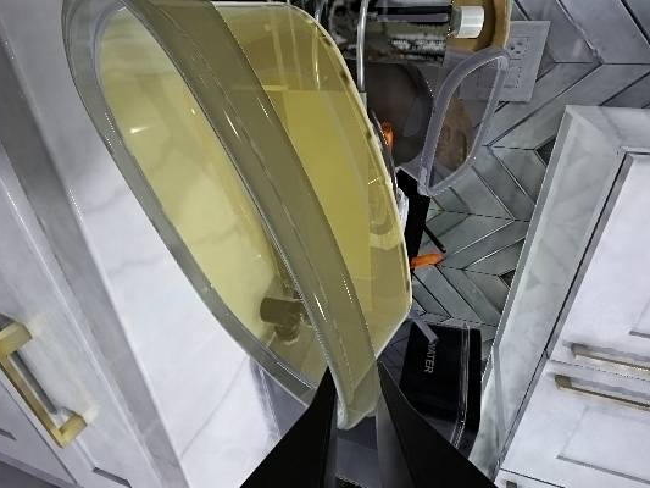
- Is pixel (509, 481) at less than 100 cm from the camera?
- Yes
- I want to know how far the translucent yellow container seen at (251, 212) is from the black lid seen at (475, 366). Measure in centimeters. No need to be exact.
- About 30 cm
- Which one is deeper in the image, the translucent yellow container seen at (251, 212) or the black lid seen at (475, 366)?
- The black lid
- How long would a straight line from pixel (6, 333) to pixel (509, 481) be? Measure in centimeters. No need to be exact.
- About 82 cm
